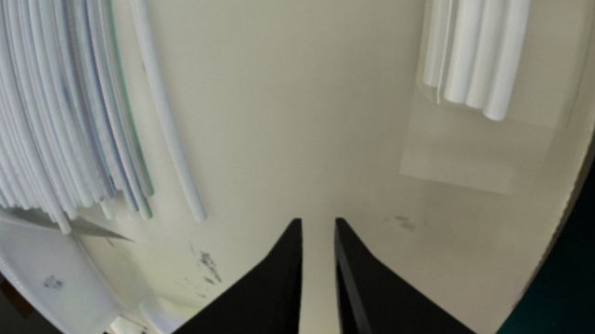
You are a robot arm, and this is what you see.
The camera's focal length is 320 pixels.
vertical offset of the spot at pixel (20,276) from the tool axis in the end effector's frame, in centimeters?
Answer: down 14.2 centimeters
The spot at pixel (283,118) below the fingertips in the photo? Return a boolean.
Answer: false
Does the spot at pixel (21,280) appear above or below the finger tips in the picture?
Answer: below
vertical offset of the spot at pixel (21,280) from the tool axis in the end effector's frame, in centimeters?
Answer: down 14.7 centimeters
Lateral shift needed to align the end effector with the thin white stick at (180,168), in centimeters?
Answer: left 7.1 centimeters
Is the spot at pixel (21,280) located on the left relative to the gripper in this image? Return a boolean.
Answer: true
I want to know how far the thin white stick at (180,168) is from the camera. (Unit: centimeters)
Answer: 15.4 centimeters
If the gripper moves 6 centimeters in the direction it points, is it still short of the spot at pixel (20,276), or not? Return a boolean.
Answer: false
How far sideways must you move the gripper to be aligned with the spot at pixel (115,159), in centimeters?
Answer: left 12.9 centimeters
